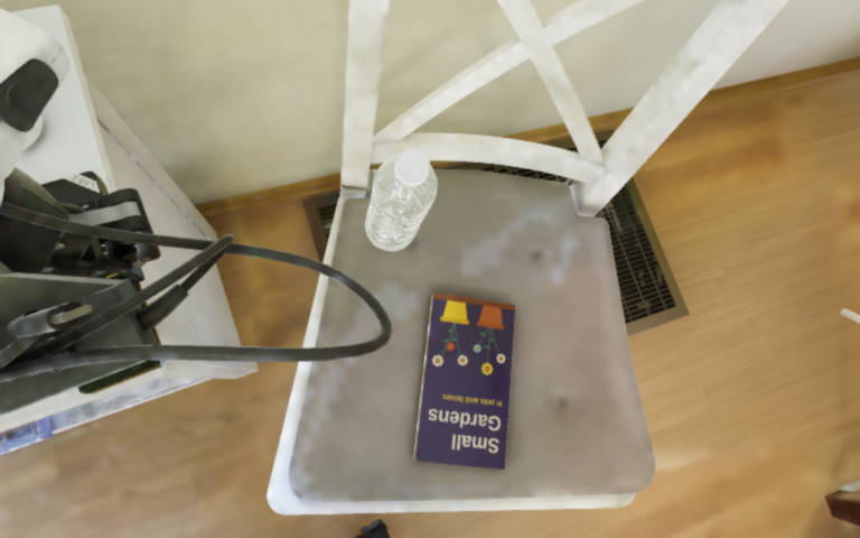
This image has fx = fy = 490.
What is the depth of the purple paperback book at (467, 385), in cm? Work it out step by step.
True span ≈ 18.8 cm
Opposite edges: (458, 464), (477, 299)
Apparent span = sqrt((477 - 458)^2 + (464 - 299)^2) = 166 px
Depth = focal length * true span / apparent span = 490 * 18.8 / 166 = 55.5 cm
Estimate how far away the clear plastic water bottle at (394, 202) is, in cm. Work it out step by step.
True span ≈ 5.9 cm
Opposite edges: (371, 194), (426, 214)
Apparent span = sqrt((426 - 371)^2 + (214 - 194)^2) = 59 px
Depth = focal length * true span / apparent span = 490 * 5.9 / 59 = 49.0 cm
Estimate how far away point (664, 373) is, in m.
1.184
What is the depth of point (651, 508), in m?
1.104
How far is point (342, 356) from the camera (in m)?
0.183
